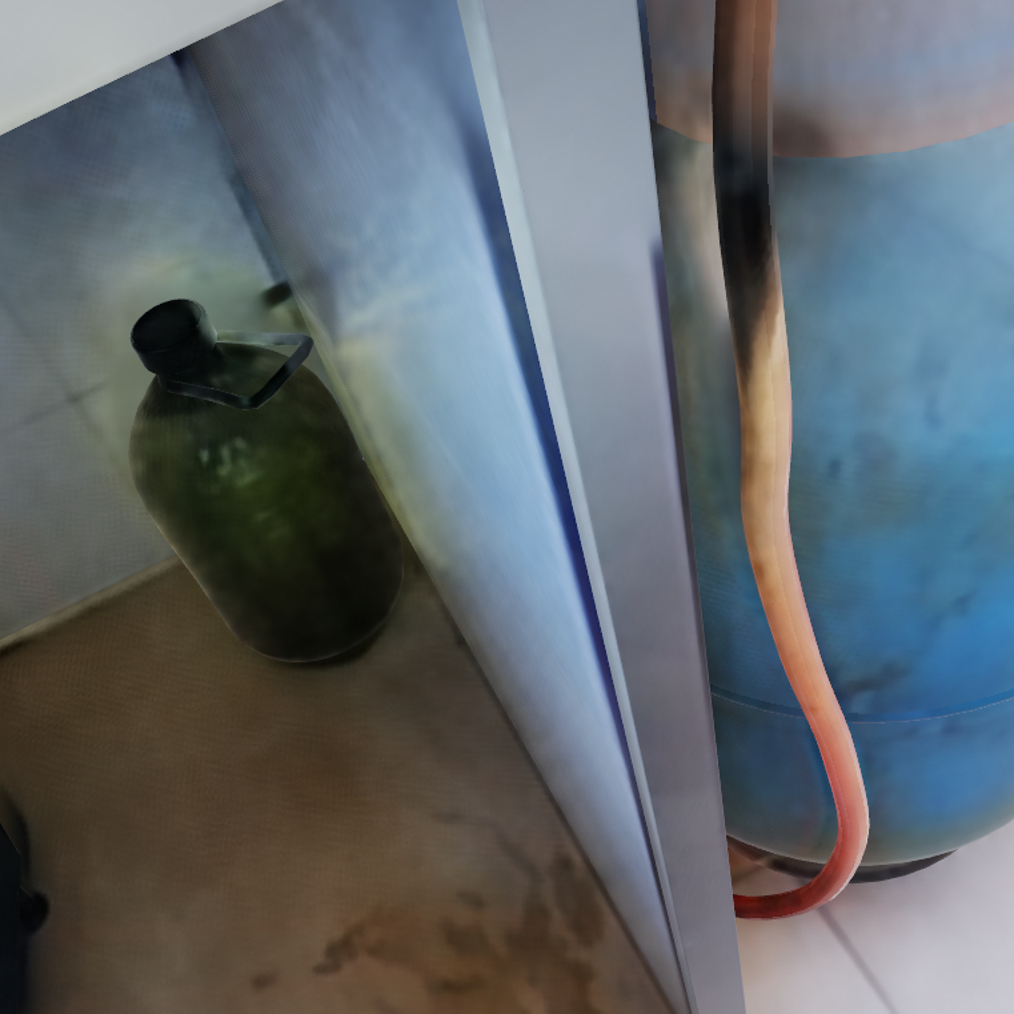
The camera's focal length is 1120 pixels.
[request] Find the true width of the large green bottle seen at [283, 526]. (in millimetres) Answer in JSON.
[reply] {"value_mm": 148}
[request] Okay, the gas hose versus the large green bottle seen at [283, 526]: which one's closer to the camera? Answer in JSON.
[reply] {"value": "gas hose"}
